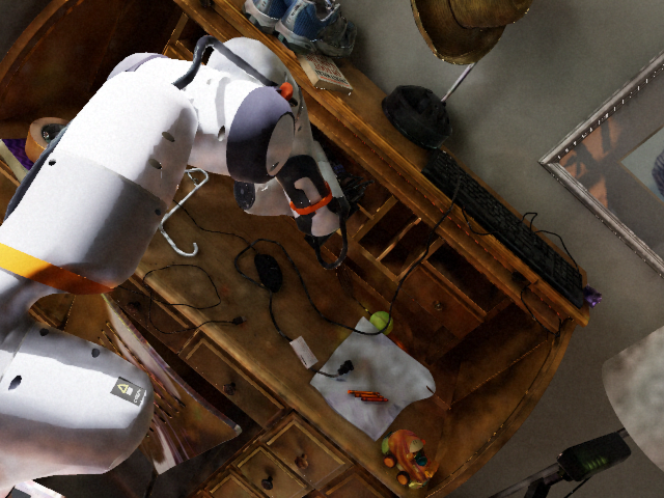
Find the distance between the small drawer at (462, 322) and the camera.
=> approx. 1.33 meters
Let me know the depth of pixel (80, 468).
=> approx. 0.48 meters
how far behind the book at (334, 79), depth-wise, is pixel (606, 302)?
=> approx. 0.26 meters
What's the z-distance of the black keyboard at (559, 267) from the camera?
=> approx. 1.23 meters
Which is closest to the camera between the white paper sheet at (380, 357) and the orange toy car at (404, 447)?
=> the orange toy car
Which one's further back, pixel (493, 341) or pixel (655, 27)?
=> pixel (493, 341)
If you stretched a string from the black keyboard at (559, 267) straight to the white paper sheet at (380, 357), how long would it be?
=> approx. 0.47 meters
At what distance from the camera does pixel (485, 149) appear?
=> approx. 1.38 meters
